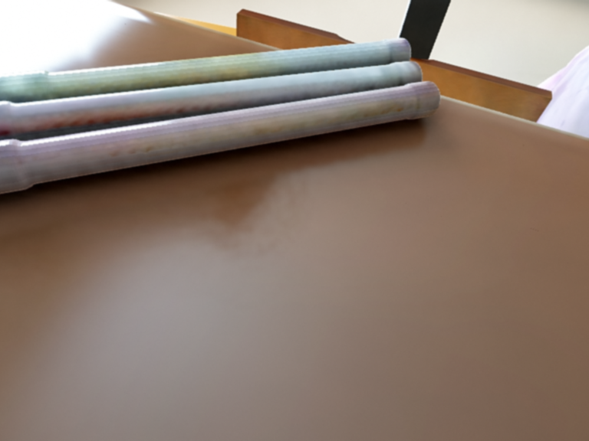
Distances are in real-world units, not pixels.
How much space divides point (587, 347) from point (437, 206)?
0.038 m

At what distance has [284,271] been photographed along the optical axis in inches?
3.09

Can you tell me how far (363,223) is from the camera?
0.291ft

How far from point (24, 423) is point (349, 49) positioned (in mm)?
113

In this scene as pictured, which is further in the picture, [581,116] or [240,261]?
[581,116]

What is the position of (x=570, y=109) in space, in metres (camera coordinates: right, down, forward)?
(0.532, -0.216, 0.820)

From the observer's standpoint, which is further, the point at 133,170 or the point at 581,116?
the point at 581,116

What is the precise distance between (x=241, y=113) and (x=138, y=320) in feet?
0.164

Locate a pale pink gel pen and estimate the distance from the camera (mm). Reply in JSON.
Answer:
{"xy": [191, 142], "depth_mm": 88}

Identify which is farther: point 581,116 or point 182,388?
point 581,116

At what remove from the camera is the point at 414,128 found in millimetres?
113

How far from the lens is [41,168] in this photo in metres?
0.079

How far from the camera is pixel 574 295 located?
8.3 cm

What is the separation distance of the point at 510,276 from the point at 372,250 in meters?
0.028

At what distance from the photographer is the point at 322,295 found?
0.076 meters

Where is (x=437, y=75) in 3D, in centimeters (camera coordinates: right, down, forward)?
(12.8, -13.1, 37.6)

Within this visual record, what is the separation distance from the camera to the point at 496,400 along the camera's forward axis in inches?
2.65

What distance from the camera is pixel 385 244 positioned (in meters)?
0.086
